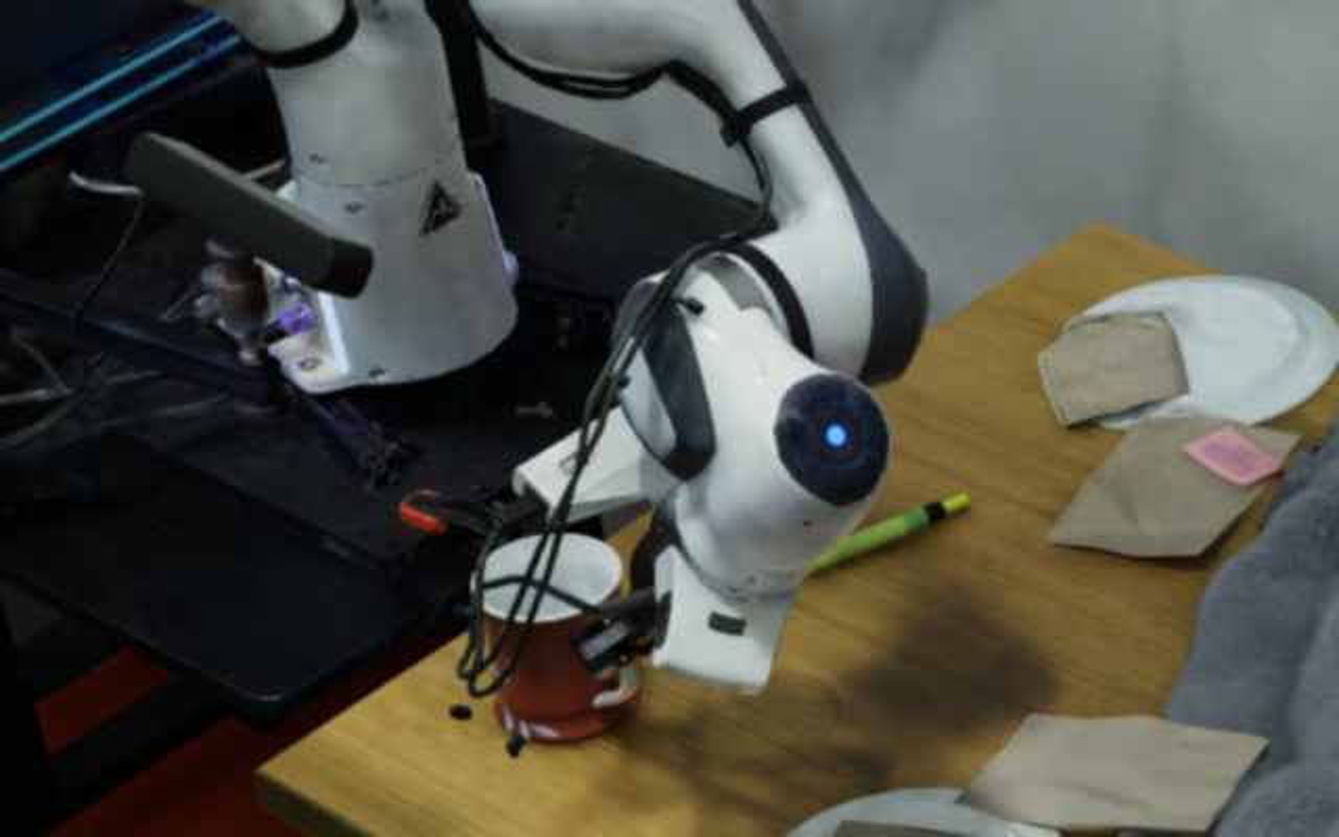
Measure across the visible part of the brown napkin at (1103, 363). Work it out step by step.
True size ≈ 9.1 cm
Opposite edges: (1042, 378), (1179, 345)
Size in pixels = √((1179 − 1042)² + (378 − 345)²) = 141 px
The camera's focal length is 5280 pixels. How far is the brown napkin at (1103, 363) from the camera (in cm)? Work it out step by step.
Distance from the camera = focal length × true size / size in pixels = 5280 × 9.1 / 141 = 340.8 cm
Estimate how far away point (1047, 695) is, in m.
3.146
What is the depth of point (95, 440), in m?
3.534
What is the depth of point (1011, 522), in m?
3.304
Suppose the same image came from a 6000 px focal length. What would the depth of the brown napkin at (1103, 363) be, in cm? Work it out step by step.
Distance from the camera = focal length × true size / size in pixels = 6000 × 9.1 / 141 = 387.2 cm
